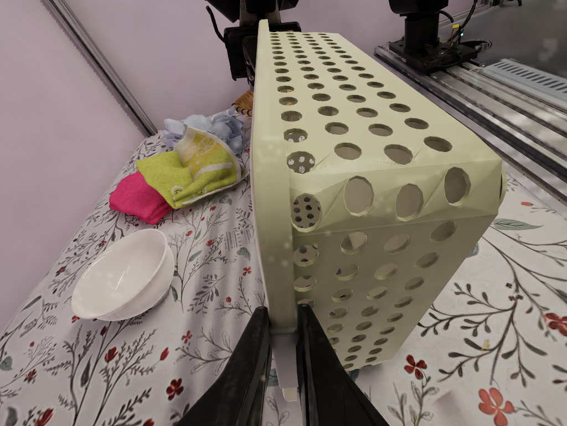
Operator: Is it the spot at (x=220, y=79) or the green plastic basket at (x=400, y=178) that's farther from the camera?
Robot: spot at (x=220, y=79)
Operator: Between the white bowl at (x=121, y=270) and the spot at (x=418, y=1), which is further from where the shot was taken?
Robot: spot at (x=418, y=1)
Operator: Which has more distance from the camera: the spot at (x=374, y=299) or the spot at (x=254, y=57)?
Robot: spot at (x=254, y=57)
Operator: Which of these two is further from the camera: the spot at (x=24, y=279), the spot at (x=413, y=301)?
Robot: spot at (x=24, y=279)
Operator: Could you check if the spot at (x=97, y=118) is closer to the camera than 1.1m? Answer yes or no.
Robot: yes
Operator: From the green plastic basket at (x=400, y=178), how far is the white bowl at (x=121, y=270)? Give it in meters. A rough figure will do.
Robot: 0.37
